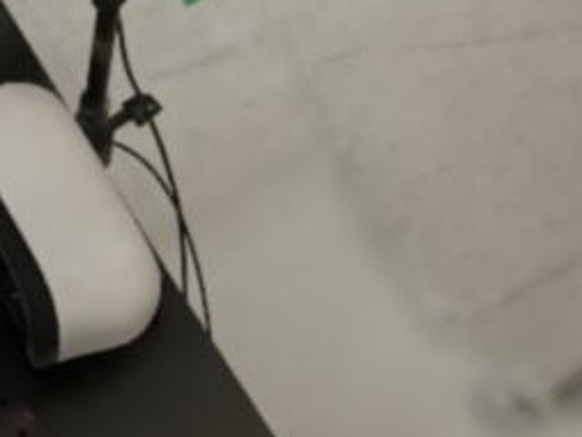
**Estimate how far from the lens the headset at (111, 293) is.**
2.36 metres

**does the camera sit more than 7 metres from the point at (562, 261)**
No

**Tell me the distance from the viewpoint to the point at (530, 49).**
3.44 metres

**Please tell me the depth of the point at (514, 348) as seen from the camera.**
3.34 metres

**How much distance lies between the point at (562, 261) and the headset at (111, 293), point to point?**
1.07 metres

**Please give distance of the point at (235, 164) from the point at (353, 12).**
0.19 metres

